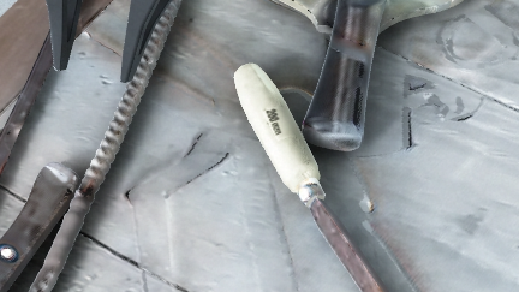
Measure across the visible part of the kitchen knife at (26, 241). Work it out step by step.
True size ≈ 1.8 cm
Endpoints: (8, 229), (37, 249)
Apparent size = √((37 - 8)² + (249 - 229)²) = 35 px
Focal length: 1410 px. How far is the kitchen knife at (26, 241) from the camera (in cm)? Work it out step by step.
Depth = focal length × true size / apparent size = 1410 × 1.8 / 35 = 72.5 cm
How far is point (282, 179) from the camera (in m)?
0.749
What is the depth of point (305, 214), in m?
0.746
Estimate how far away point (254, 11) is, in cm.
84.4
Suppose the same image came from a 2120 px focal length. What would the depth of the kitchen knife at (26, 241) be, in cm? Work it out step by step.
Depth = focal length × true size / apparent size = 2120 × 1.8 / 35 = 109.0 cm
